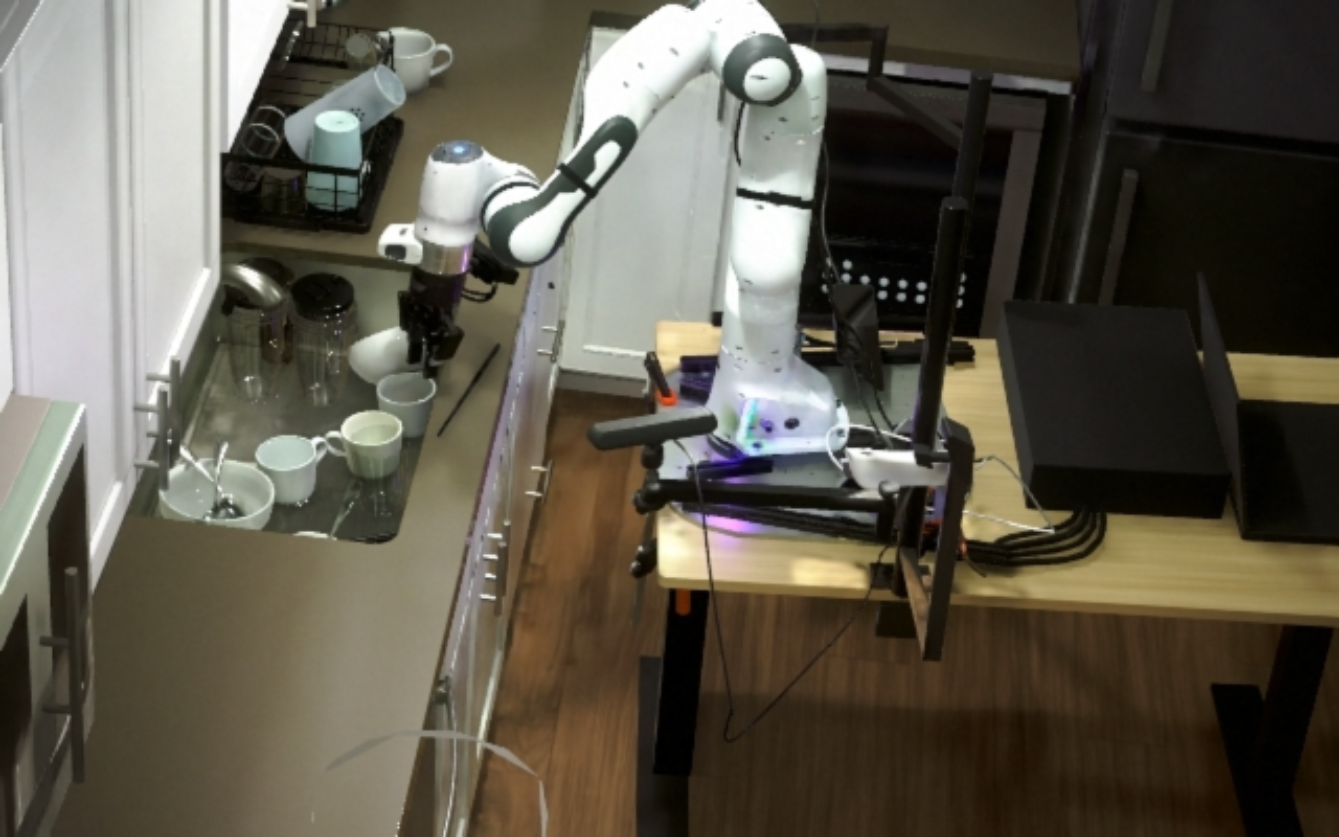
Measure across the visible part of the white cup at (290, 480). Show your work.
True span ≈ 10.7 cm
Edges: (290, 435), (290, 505)
Span in pixels = 505 − 435 = 70 px
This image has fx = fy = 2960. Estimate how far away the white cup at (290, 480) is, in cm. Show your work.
Depth = focal length × true span / span in pixels = 2960 × 10.7 / 70 = 452.5 cm
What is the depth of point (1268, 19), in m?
5.18
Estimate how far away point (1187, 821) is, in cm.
503.1
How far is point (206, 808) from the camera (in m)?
3.51
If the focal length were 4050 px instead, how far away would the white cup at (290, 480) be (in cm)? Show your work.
Depth = focal length × true span / span in pixels = 4050 × 10.7 / 70 = 619.1 cm
